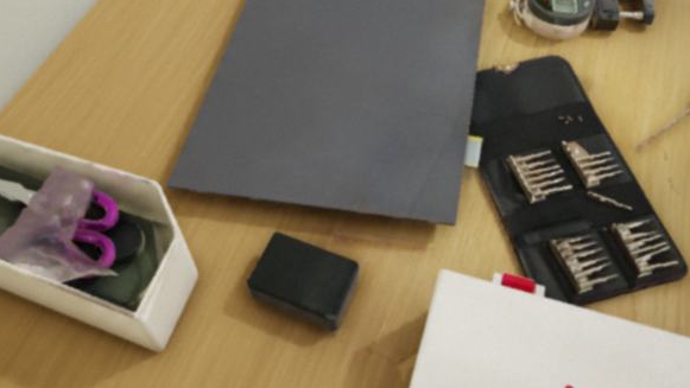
[request] how much further is the dark grey rectangular slab at (339, 50) than the crumpled translucent wrapper at (33, 233) from the cam
(Unit: meters)
[reply] 0.120 m
[request] Distance from camera: which is greater, the black bit wallet at (529, 96) or the small black case at (292, 279)?
[reply] the black bit wallet
[request] Now determine: the spot at (52, 134) or the spot at (77, 362), which is farther from the camera?
[reply] the spot at (52, 134)
[request] How far would I have to move to get from the small black case at (292, 279) to the crumpled translucent wrapper at (33, 233) in a straight line (meters)?
[reply] 0.160 m
[request] Range to the spot at (170, 55) (meters)?
[reply] 0.550 m
[request] The spot at (573, 86): more than 0.3 m from the lens or not? Write 1 for yes and 0 for no.
[reply] 1
[request] What is the distance between the camera and the spot at (584, 114) (meters)?
[reply] 0.507 m
